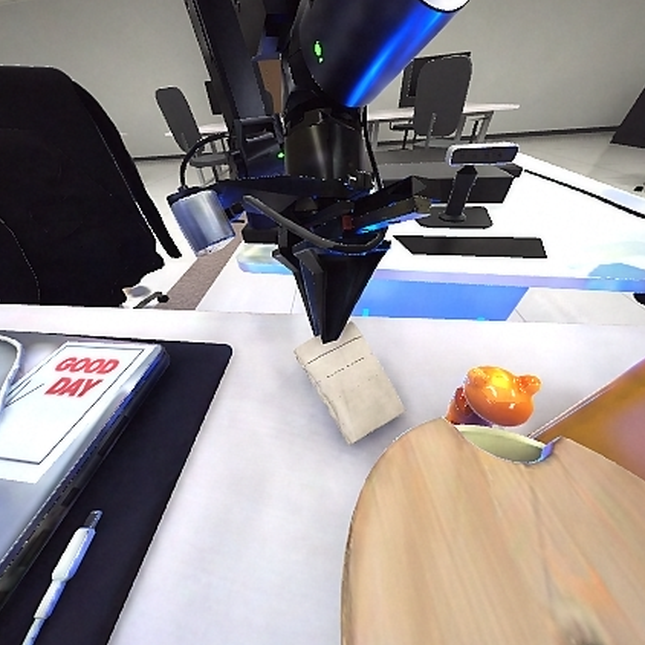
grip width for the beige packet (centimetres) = 5.0
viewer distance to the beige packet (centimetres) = 15.8
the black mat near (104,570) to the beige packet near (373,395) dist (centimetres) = 16.9
